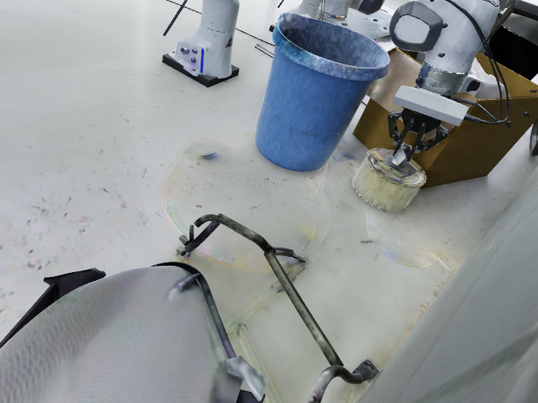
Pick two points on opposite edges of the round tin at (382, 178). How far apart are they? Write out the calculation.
Physical span ≈ 14.6 cm
Edges: (361, 165), (413, 197)
Apparent span = √((413 - 361)² + (197 - 165)²) = 61 px
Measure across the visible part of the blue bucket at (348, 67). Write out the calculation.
Physical span ≈ 39.1 cm
Edges: (299, 172), (337, 24)
Apparent span = √((337 - 299)² + (172 - 24)²) = 153 px
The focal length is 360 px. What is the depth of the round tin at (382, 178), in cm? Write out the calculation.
Distance = focal length × physical span / apparent span = 360 × 14.6 / 61 = 86.2 cm
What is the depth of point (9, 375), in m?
0.335
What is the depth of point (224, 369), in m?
0.367
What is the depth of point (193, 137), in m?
0.964
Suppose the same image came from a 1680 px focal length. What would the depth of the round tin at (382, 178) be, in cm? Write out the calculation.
Distance = focal length × physical span / apparent span = 1680 × 14.6 / 61 = 402.1 cm
